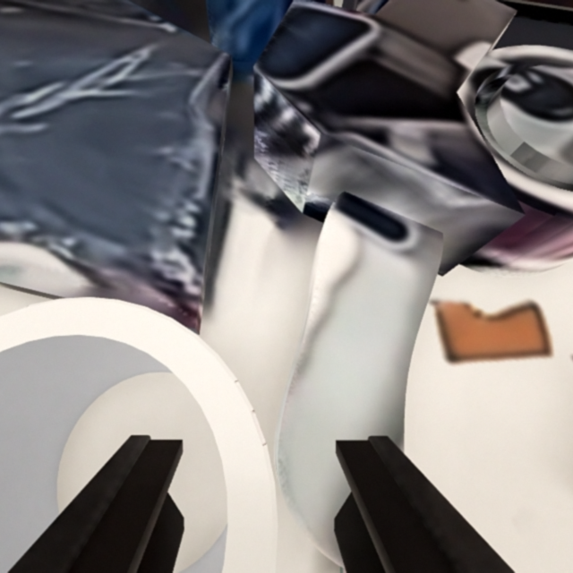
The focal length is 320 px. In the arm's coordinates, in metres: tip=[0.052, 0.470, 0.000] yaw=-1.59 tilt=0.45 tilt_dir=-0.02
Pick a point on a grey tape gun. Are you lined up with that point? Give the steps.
Grey tape gun: at (519, 168)
Where the gripper would land: (257, 452)
Offset right in the picture ~ 0.108 m
Offset up in the picture ~ 0.108 m
Picture right, in the arm's axes = (cos(yaw), sin(yaw)) = (cos(-1.59), sin(-1.59)) = (-0.019, -1.000)
Picture up, in the arm's axes = (-sin(yaw), cos(yaw)) = (1.000, -0.019)
Move = offset right * picture right + offset up * picture up = 0.108 * (-0.019, -1.000) + 0.108 * (1.000, -0.019) = (0.106, -0.110) m
Goal = tip + move = (0.052, 0.470) + (0.106, -0.110) = (0.158, 0.360) m
Distance to move = sqrt(0.106**2 + (-0.110)**2) = 0.153 m
Lined up (within 0.02 m)? 0.153 >= 0.02, so no
